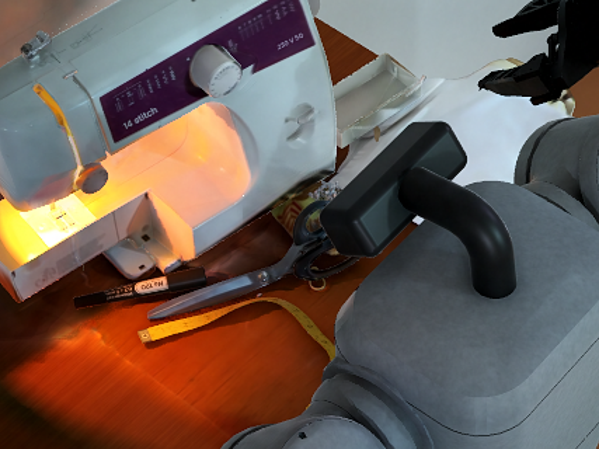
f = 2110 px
Measured point to point, the black marker seen at 155,288 and the point at 449,264 are 68 cm apart.
The real-world distance between the black handled scissors seen at 313,239 and the white tray seen at 387,94 is approximately 21 cm.
The distance separating the black cylinder seen at 96,299 and the yellow tape measure seen at 309,327 is roughly 23 cm.
